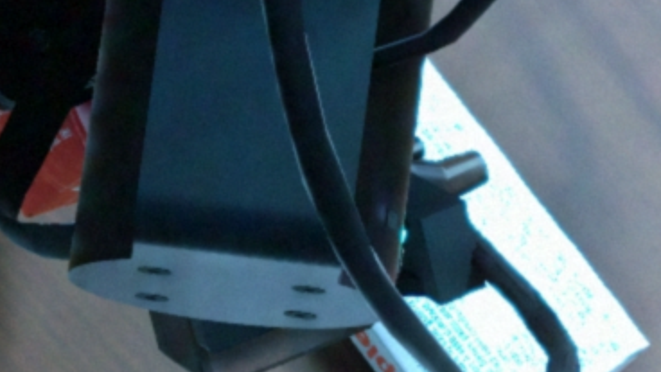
Input: I want to know how far the spot at pixel <392, 142> is from the camera.
Output: 811 millimetres.
Input: What is the Euclidean distance between the spot at pixel <0, 90> and the spot at pixel <45, 367>?
Output: 211 millimetres.
Input: How far does the spot at pixel <214, 198> lie from the point of view of this shot?
Output: 782 millimetres.
Input: Would the spot at pixel <0, 90> be more than 700 millimetres from the camera in this shot? Reply YES or NO.
Output: YES.
Input: i need the depth for the spot at pixel <45, 367>
Output: 1101 millimetres.
